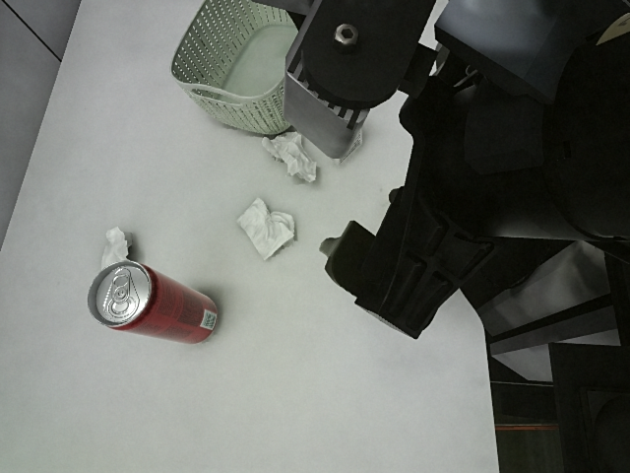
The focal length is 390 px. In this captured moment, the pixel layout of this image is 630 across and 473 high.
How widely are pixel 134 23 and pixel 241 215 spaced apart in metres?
0.41

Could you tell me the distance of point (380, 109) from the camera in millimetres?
510

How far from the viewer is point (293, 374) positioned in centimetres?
41.2

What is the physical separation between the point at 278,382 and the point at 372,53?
0.38 metres

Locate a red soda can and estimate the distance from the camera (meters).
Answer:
(192, 312), 0.377 meters

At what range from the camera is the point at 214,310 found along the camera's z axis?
16.95 inches

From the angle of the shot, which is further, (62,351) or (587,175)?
(62,351)

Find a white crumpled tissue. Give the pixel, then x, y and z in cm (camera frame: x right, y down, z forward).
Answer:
(284, 147), at (-3.8, -11.2, 49.4)

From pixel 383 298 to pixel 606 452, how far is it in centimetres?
28.9

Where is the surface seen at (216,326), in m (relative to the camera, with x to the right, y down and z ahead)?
(-0.111, 0.101, 0.442)

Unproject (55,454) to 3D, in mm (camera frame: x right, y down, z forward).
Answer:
(-277, 233, 419)

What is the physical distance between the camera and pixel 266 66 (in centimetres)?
55.5

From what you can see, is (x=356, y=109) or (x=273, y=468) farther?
(x=273, y=468)

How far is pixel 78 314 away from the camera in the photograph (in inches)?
18.53

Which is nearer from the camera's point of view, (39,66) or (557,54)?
(557,54)

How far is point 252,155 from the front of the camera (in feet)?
1.69

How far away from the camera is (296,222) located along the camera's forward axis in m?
0.47

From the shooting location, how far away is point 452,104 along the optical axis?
13.6 centimetres

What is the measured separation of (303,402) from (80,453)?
9.64 inches
